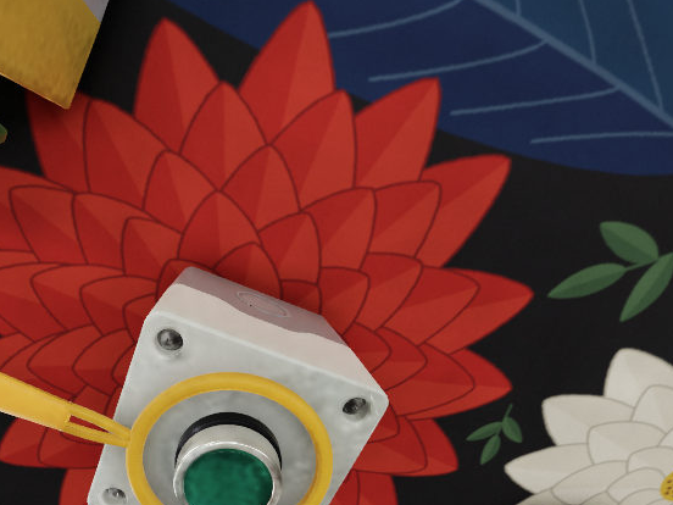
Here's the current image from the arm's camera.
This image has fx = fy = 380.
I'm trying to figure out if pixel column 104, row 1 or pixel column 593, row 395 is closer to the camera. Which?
Pixel column 104, row 1

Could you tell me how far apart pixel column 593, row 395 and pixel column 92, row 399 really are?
24.4cm

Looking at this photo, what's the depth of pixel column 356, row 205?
17.2cm

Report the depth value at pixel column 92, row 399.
14.9cm

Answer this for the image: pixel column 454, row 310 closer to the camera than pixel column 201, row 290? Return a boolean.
False

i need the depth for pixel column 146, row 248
15.0cm

